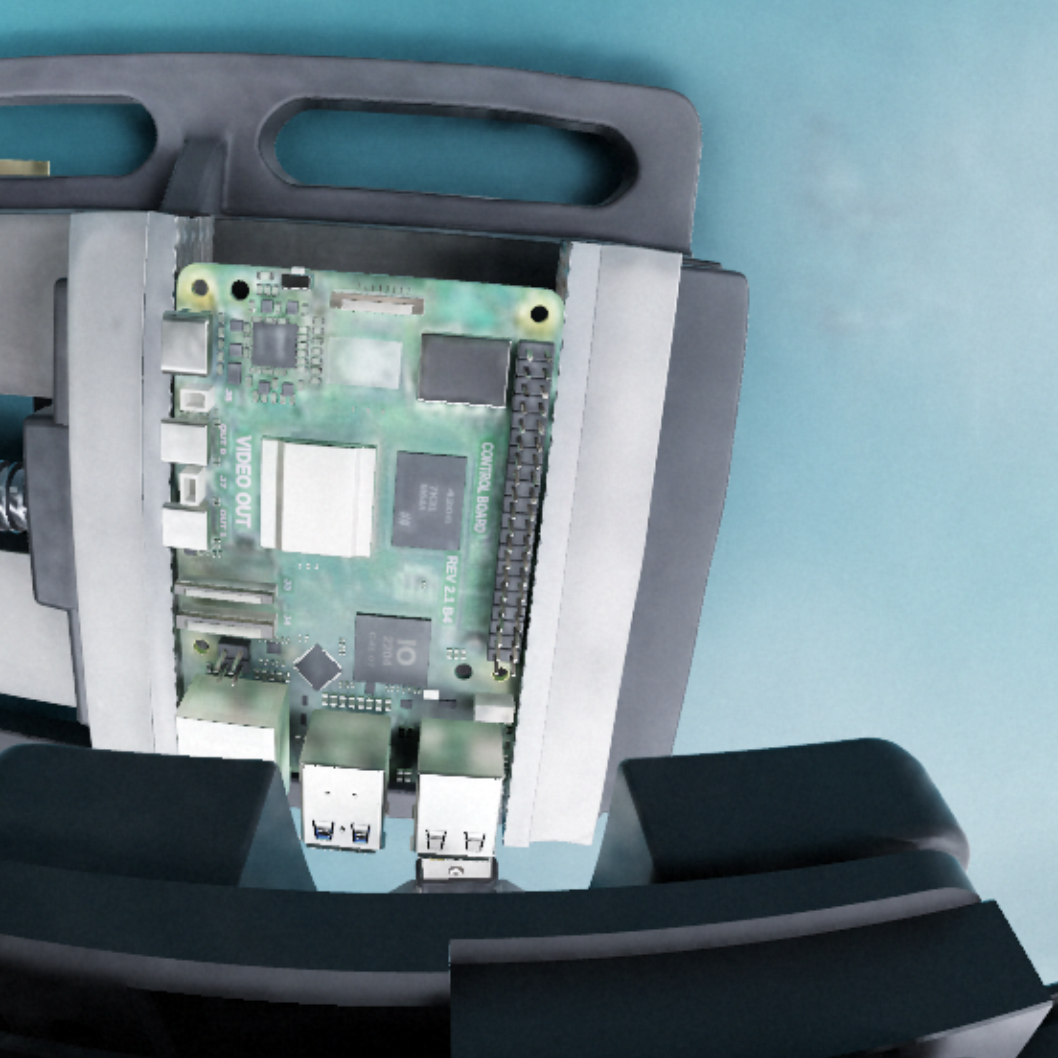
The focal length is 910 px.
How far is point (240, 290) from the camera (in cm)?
15.1
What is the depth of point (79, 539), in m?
0.13
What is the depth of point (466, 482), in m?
0.13
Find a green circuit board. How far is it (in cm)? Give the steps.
Location: (363, 472)
Endpoints: (163, 544), (534, 578)
Apparent size = sqrt((534 - 163)^2 + (578 - 544)^2) = 373 px
True size: about 5.6 cm
Distance from the camera = focal length * true size / apparent size = 910 * 5.6 / 373 = 13.7 cm
